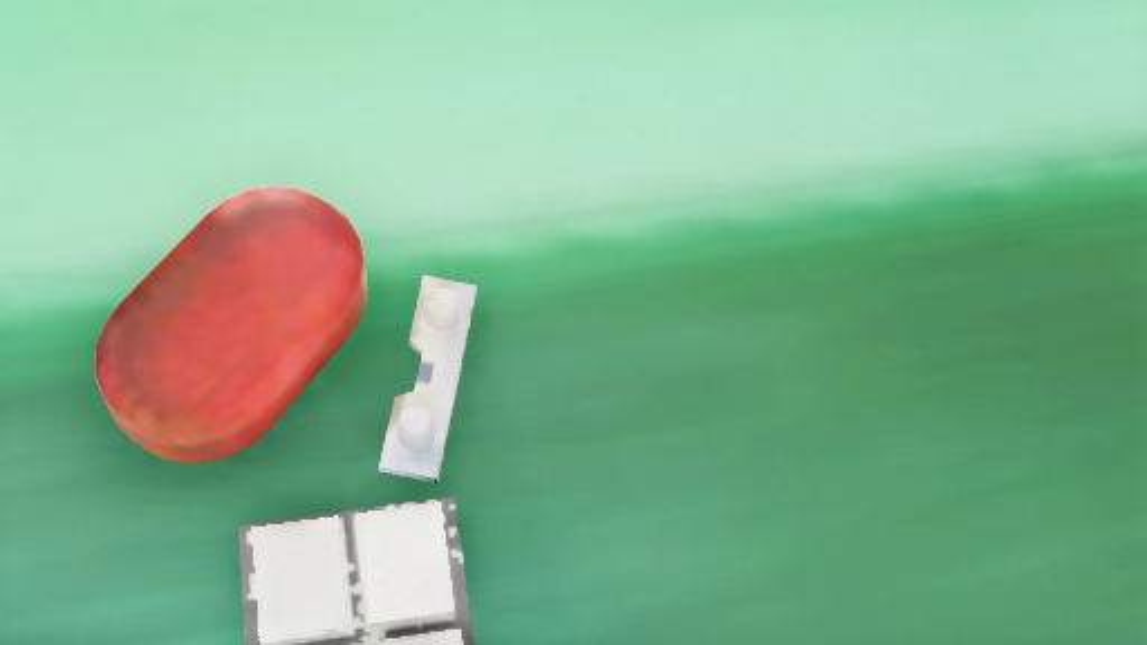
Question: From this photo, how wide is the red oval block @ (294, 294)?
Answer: 3.4 centimeters.

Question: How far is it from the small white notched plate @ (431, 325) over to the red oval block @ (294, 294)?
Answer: 2.8 centimeters.

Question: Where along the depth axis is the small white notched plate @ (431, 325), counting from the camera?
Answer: 26.2 centimeters.

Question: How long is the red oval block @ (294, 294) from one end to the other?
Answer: 5.5 centimeters.

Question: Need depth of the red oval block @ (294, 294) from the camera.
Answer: 24.8 centimeters.

